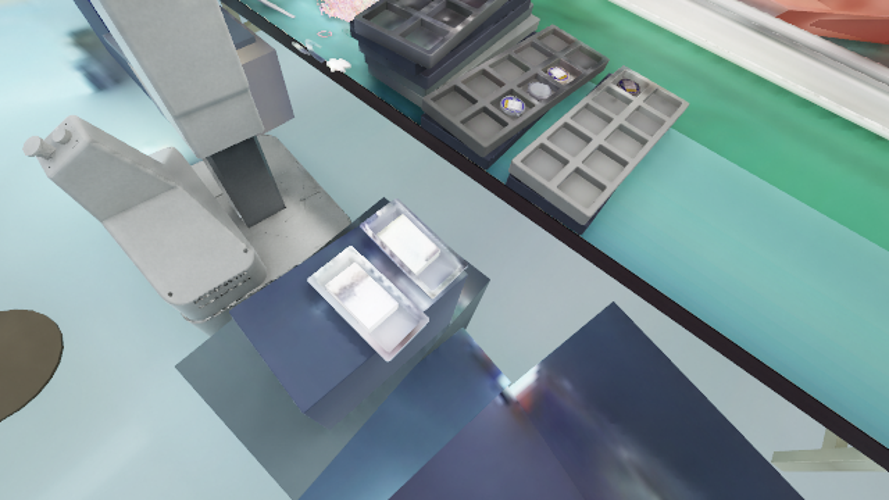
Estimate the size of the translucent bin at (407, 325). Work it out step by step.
Actual size ≈ 18.1 cm
Edge pixels: (329, 262), (408, 341)
Size in the image = √((408 - 329)² + (341 - 262)²) = 112 px
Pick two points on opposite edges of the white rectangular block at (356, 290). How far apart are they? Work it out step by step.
Actual size ≈ 10.3 cm
Edge pixels: (340, 273), (384, 319)
Size in the image = √((384 - 340)² + (319 - 273)²) = 64 px
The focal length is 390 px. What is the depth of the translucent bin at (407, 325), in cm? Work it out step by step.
Distance from the camera = focal length · actual size / size in the image = 390 · 18.1 / 112 = 63.0 cm
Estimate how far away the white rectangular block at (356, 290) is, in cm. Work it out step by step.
Distance from the camera = focal length · actual size / size in the image = 390 · 10.3 / 64 = 62.8 cm
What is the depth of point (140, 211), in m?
0.854
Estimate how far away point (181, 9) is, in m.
0.616
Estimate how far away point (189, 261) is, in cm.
89.1
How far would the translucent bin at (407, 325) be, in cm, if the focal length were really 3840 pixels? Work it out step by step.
Distance from the camera = focal length · actual size / size in the image = 3840 · 18.1 / 112 = 620.6 cm
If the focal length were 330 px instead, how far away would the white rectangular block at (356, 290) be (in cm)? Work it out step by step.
Distance from the camera = focal length · actual size / size in the image = 330 · 10.3 / 64 = 53.1 cm
